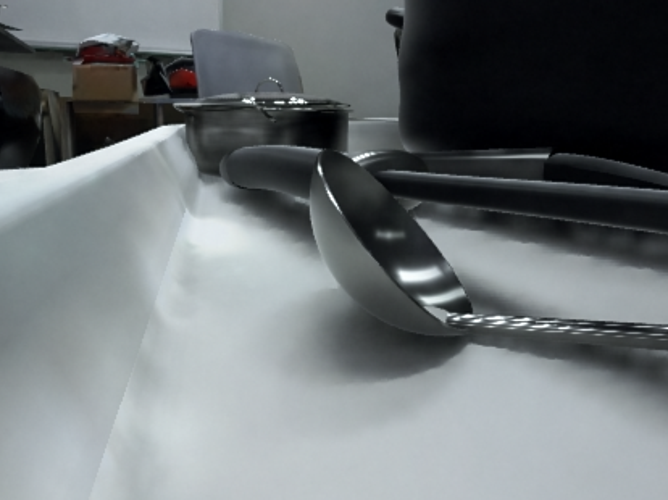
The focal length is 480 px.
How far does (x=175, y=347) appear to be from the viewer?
0.225ft

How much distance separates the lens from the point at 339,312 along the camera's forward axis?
0.267 ft

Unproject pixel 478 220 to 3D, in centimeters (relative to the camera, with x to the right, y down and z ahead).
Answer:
(4.5, -1.1, 15.1)

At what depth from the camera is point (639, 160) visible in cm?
12.5

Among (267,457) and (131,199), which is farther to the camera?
(131,199)

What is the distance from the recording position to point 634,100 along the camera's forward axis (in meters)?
0.12

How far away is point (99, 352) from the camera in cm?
4.9

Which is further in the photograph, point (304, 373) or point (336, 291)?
point (336, 291)

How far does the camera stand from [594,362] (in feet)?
0.22

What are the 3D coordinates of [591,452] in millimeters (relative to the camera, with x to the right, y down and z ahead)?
(25, 19, 51)

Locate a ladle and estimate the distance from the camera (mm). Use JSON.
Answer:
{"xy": [371, 260], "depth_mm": 60}

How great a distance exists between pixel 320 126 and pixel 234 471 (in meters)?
0.20

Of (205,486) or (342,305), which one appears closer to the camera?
(205,486)

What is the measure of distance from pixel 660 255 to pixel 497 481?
3.75 inches

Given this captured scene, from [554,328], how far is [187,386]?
0.05 metres

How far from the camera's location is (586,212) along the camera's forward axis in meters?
0.07

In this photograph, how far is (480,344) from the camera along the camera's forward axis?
0.235 feet

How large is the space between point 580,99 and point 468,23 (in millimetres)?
45
